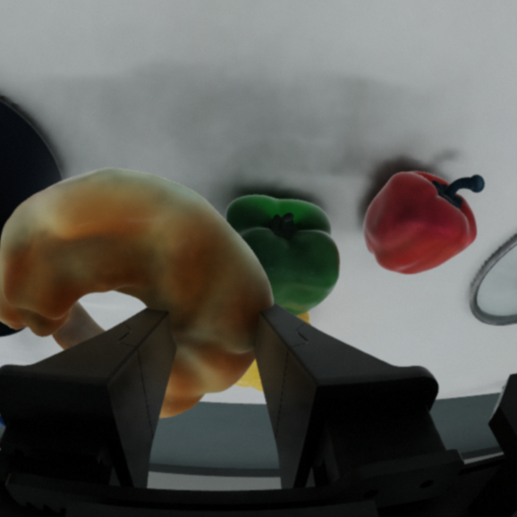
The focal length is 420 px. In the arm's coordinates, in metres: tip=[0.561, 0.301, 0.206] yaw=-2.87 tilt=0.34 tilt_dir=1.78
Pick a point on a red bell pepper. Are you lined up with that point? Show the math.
Red bell pepper: at (428, 211)
Where the gripper would land: (225, 120)
Offset right in the picture ≈ 0.115 m
Offset up in the picture ≈ -0.021 m
Picture right, in the arm's axes = (cos(yaw), sin(yaw)) = (cos(-2.87), sin(-2.87)) = (-0.963, -0.268)
Picture up, in the arm's axes = (-sin(yaw), cos(yaw)) = (0.268, -0.963)
Move = offset right × picture right + offset up × picture up = 0.115 × (-0.963, -0.268) + (-0.021) × (0.268, -0.963) = (-0.116, -0.011) m
Goal = tip + move = (0.561, 0.301) + (-0.116, -0.011) = (0.445, 0.290) m
Length of the move = √((-0.116)² + (-0.011)²) = 0.117 m
Lined up (within 0.02 m)? 0.117 ≥ 0.02, so no
